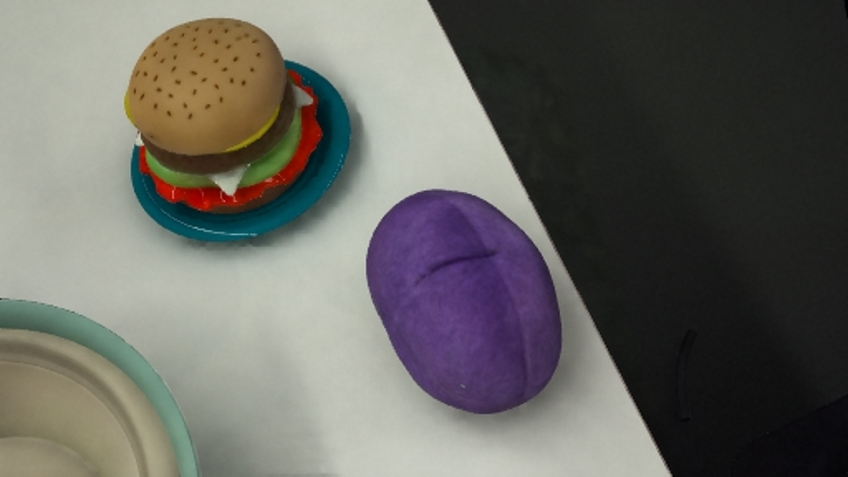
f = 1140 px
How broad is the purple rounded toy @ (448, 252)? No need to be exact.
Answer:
6cm.
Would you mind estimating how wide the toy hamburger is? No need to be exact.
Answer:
8cm.
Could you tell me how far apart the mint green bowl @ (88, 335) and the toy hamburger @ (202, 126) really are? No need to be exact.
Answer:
10cm.
